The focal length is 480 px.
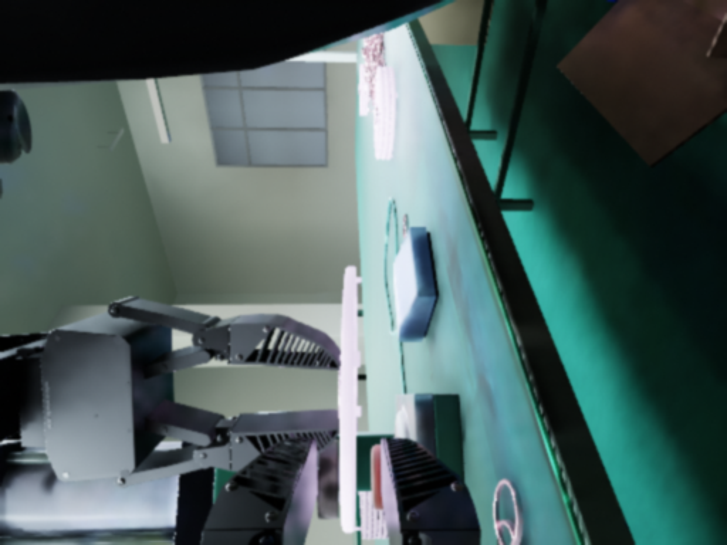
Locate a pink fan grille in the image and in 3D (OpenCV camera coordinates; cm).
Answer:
(345, 408), at (-0.7, 5.7, 20.3)

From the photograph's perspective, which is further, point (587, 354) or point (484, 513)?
point (587, 354)

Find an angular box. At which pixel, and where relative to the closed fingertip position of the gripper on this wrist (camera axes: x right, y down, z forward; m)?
(419, 314), offset (0.055, -0.039, 0.234)

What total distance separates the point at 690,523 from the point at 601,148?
107.0 cm

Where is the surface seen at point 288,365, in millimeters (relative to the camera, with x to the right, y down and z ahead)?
(-40, 50, 260)

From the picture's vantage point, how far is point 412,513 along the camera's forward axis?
0.451 feet

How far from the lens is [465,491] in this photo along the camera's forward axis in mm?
149

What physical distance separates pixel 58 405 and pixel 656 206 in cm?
140.6

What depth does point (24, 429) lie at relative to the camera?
254 mm

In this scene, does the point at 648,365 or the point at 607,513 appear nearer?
the point at 607,513

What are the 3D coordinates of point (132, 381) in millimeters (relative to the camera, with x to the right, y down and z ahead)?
(-118, 56, 247)

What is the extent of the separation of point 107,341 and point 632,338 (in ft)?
4.781

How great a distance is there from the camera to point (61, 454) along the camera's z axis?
250mm

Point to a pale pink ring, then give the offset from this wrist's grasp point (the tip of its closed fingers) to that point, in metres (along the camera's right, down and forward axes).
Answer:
(500, 487), offset (0.076, 0.035, 0.054)

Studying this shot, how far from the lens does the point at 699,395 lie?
1.124 m

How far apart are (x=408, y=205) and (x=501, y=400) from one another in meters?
0.380

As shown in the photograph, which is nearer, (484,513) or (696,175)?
(484,513)

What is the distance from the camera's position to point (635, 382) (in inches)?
53.82

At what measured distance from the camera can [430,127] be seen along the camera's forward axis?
1.476 feet

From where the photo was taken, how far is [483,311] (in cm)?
28.6
